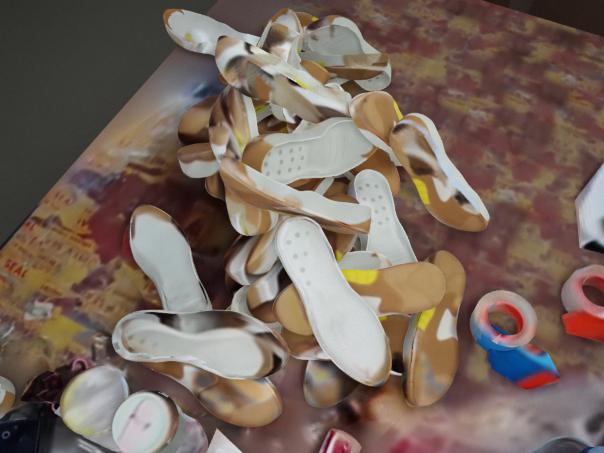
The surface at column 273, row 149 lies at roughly 0.847 metres from the camera.
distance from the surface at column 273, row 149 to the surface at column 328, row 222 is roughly 0.135 metres
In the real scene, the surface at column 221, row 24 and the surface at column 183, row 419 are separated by 0.921 metres, point to point.
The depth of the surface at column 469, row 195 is 0.982 metres.
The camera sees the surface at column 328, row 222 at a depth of 0.863 metres.
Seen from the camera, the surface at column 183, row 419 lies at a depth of 0.751 metres.
